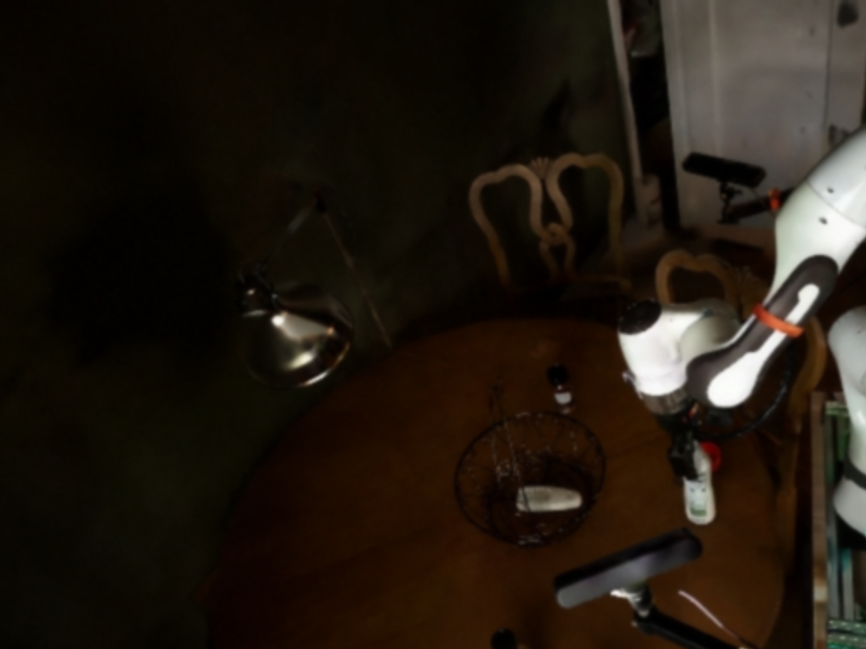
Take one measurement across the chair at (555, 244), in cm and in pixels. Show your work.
Real size ≈ 41.3 cm
Edge pixels: (491, 251), (621, 237)
Apparent size = √((621 − 491)² + (251 − 237)²) = 131 px
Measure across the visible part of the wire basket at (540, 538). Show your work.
Real size ≈ 28.5 cm
Edge pixels: (491, 535), (560, 414)
Apparent size = √((560 − 491)² + (535 − 414)²) = 139 px
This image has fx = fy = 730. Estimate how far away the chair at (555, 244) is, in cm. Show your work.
Distance from the camera = focal length × real size ÷ apparent size = 730 × 41.3 ÷ 131 = 230.1 cm
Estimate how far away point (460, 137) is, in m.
2.28
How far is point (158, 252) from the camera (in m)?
1.52
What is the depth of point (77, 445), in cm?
145.6
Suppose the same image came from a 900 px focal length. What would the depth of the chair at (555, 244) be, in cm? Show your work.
Distance from the camera = focal length × real size ÷ apparent size = 900 × 41.3 ÷ 131 = 283.7 cm
